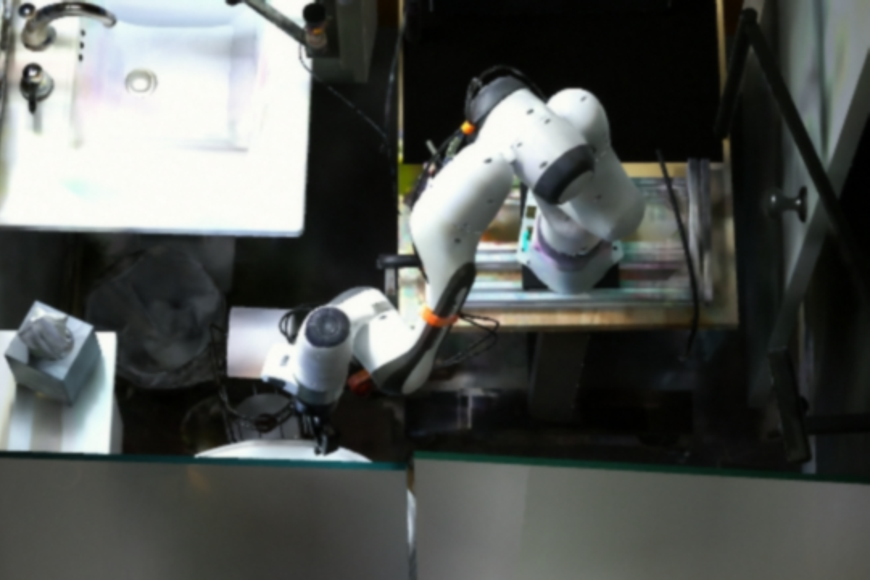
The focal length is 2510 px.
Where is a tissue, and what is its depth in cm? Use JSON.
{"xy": [42, 342], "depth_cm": 419.6}
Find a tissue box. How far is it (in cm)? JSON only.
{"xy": [65, 387], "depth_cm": 424.5}
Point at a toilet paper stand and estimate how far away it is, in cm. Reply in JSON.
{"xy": [226, 408], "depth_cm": 480.3}
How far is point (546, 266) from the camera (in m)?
4.354
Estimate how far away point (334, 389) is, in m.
3.930
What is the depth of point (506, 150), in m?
3.757
